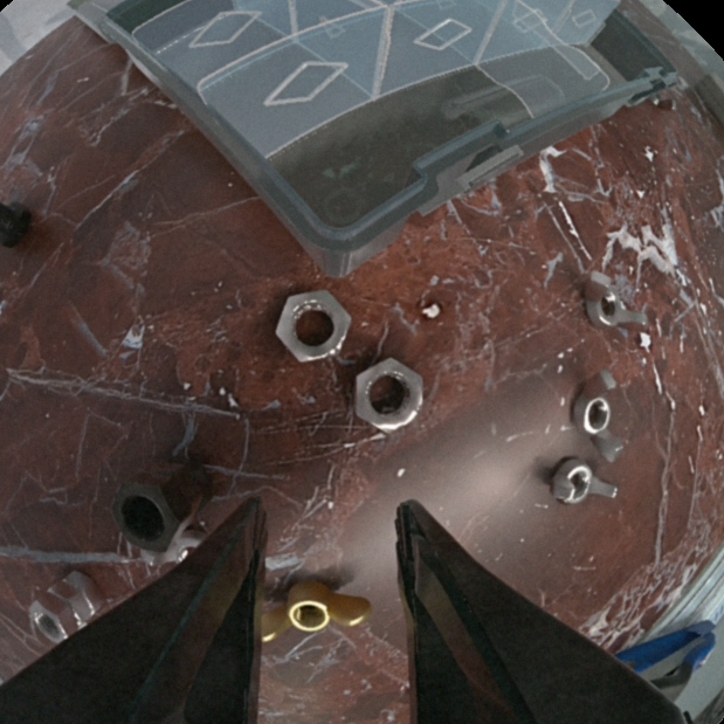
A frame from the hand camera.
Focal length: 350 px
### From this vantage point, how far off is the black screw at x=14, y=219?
0.108 meters

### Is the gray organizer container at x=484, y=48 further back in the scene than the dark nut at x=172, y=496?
yes

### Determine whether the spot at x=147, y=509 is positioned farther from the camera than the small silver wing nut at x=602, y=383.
no

